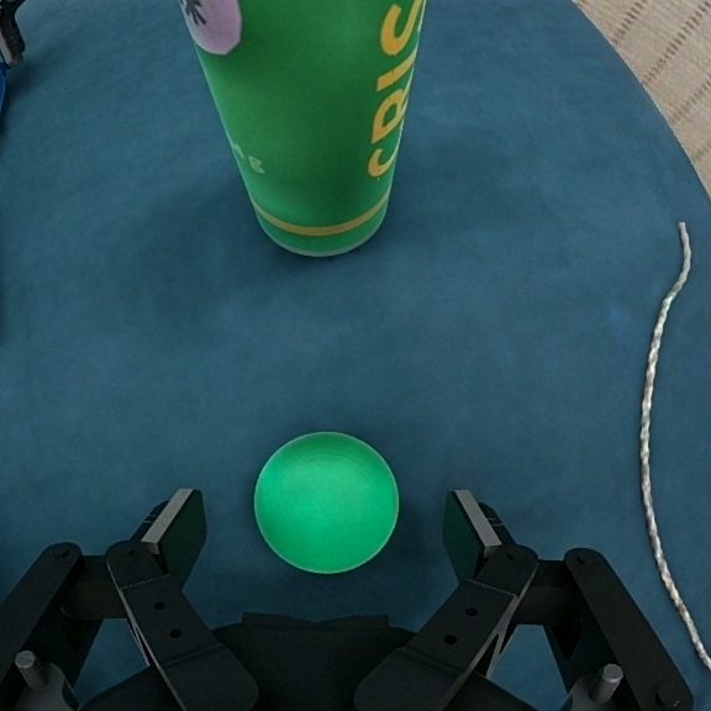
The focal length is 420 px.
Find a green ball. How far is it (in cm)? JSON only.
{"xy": [298, 498], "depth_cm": 12.3}
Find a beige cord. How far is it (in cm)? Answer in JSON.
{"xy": [665, 573], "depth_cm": 15.5}
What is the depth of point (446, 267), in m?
0.189
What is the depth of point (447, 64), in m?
0.214
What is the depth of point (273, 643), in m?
0.068
